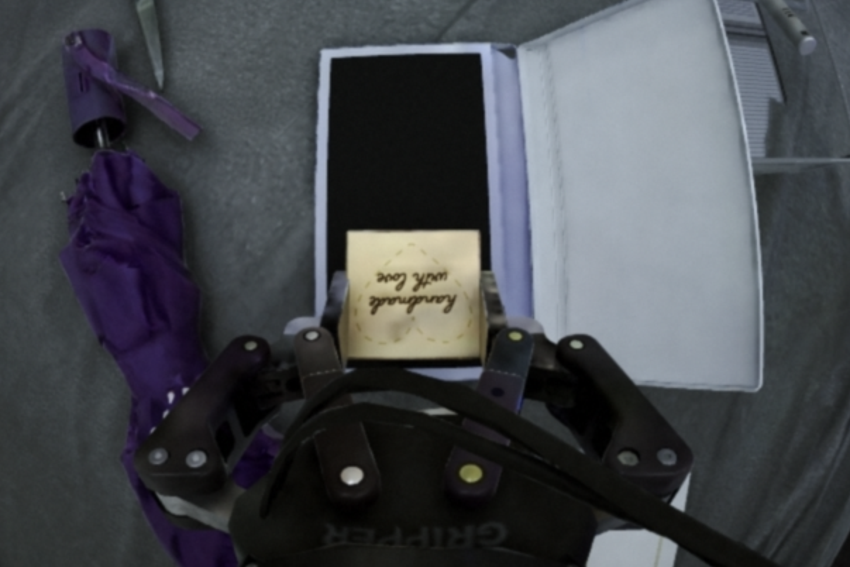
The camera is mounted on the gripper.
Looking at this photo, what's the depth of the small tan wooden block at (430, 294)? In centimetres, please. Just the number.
18.1
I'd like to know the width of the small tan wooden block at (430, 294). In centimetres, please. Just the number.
4.8
